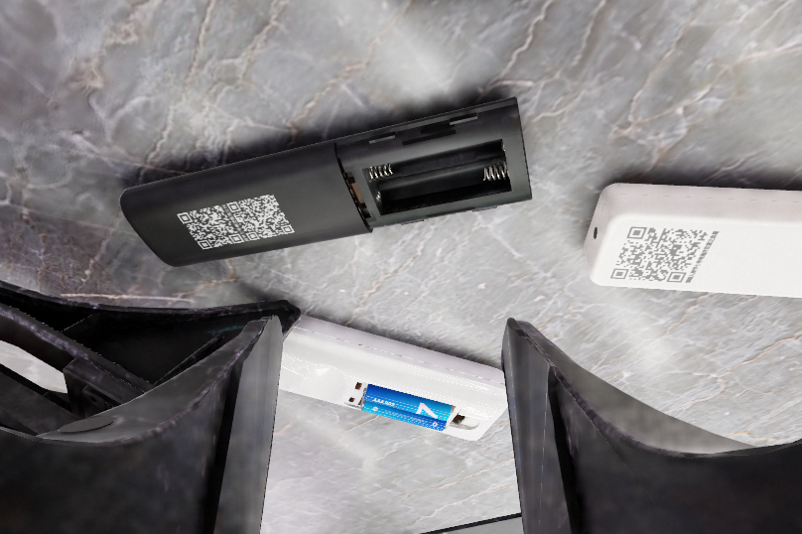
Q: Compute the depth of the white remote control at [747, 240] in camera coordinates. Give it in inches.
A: around 6.9 in
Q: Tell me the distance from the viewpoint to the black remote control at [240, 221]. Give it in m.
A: around 0.197 m
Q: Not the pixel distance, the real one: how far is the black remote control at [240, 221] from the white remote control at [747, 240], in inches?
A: around 7.0 in
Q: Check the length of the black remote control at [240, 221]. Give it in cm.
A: around 14.8 cm
